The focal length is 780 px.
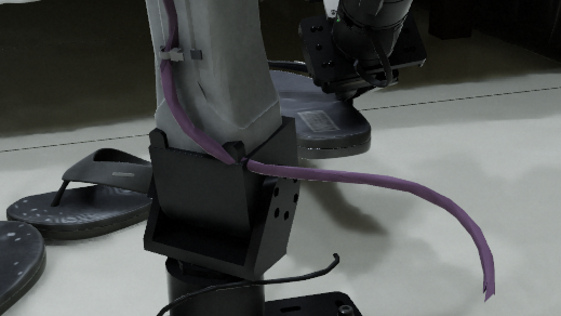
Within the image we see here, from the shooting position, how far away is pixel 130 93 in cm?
121.3

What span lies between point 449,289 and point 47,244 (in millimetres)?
380

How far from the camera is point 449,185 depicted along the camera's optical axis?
2.820ft

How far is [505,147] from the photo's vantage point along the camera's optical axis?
0.962 metres

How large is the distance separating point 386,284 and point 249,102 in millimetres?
290

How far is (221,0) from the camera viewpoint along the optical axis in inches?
15.90

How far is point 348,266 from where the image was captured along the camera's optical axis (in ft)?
2.281

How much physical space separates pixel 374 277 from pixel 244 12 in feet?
1.072

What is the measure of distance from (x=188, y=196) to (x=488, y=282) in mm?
179

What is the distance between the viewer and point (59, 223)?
29.02 inches

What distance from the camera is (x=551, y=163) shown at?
2.992 ft

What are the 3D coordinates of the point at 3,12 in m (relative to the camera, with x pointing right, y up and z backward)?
(-0.680, 0.358, -1.887)

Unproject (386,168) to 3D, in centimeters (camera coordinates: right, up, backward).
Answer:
(12.1, -1.3, -90.8)

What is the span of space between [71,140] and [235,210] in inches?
24.67

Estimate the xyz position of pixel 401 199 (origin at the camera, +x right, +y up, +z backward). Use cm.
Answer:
(12.6, -4.4, -82.7)

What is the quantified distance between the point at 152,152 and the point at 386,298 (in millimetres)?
276

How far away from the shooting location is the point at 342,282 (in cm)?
66.9

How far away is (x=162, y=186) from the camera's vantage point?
469 millimetres
